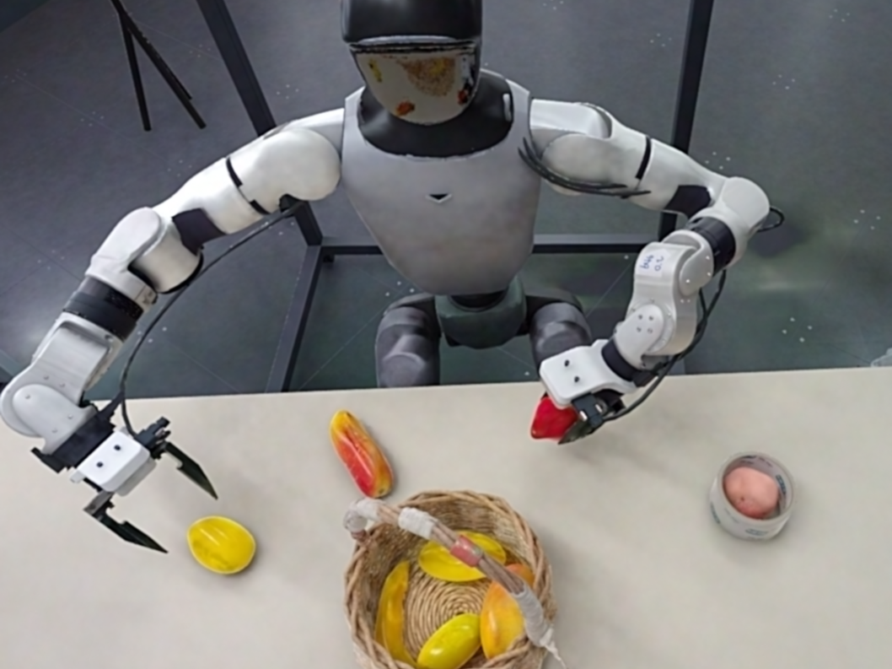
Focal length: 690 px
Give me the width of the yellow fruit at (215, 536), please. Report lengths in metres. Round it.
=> 0.07
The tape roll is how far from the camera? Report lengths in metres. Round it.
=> 0.76
